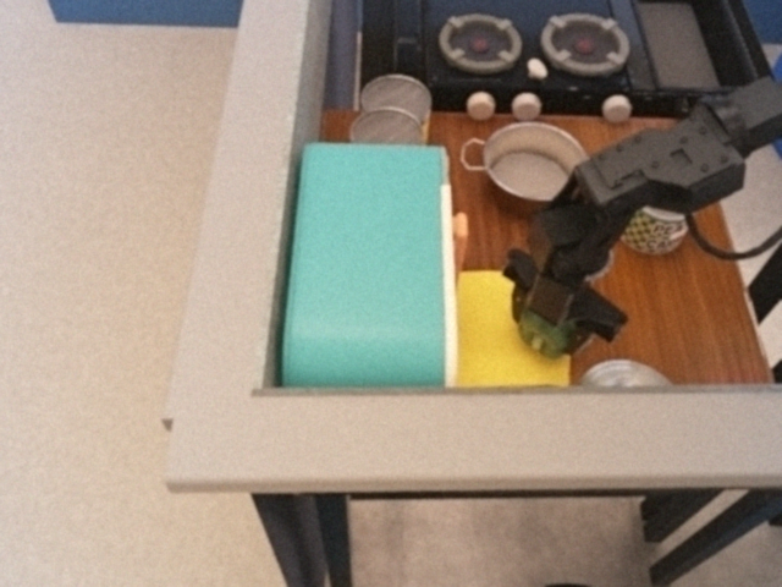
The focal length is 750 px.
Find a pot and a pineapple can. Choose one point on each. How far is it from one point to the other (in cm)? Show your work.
Pot: pixel (523, 180), depth: about 73.7 cm
Pineapple can: pixel (424, 115), depth: about 70.9 cm
Difference in the image plane: about 11.4 cm
Depth difference = 73.7 - 70.9 = 2.8 cm
Straight-line distance = sqrt(difference in the image plane^2 + depth difference^2) = sqrt(11.4^2 + 2.8^2) = 11.7 cm
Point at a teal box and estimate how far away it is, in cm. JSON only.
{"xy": [402, 308], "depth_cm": 47.9}
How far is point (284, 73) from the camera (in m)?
0.58
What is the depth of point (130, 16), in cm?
190.5
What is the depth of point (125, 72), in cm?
183.0
